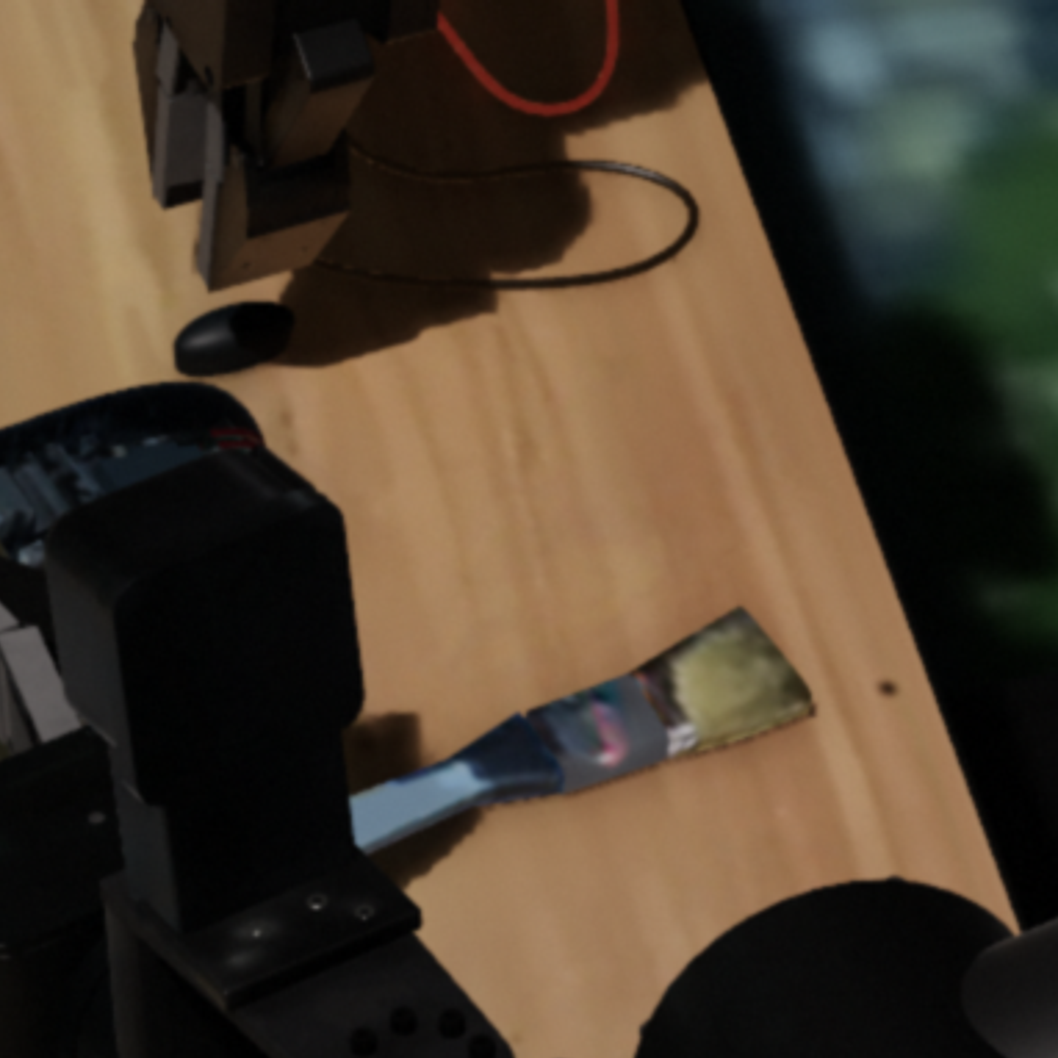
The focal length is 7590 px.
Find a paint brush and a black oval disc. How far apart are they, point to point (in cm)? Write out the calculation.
Paint brush: at (666, 702), depth ≈ 173.5 cm
Black oval disc: at (214, 342), depth ≈ 179.7 cm
Offset in the image plane ≈ 13.4 cm
Depth offset = 179.7 - 173.5 = 6.2 cm
Total distance = sqrt(offset in the image plane^2 + depth offset^2) = sqrt(13.4^2 + 6.2^2) = 14.8 cm
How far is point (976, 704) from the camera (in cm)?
232.9
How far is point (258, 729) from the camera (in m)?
1.300
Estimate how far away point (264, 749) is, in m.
1.302
